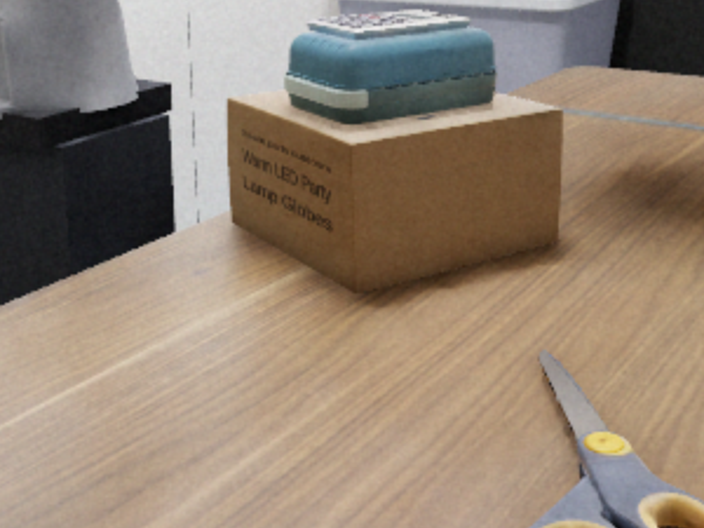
Prompt: More than 90 millimetres wide: is that true of the blue rounded case near (421, 78)? Answer yes or no.
Response: No.

Prompt: Does the brown cardboard box near (447, 177) fit in 57 millimetres of space side to side? Answer yes or no.
Response: No.

Prompt: distance the grey scissors near (634, 515) and the brown cardboard box near (447, 177)
Tell me briefly.
Response: Roughly 270 millimetres in a straight line.

Prompt: What is the longest dimension of the brown cardboard box near (447, 177)? Tell me briefly.
Response: Somewhere around 209 millimetres.

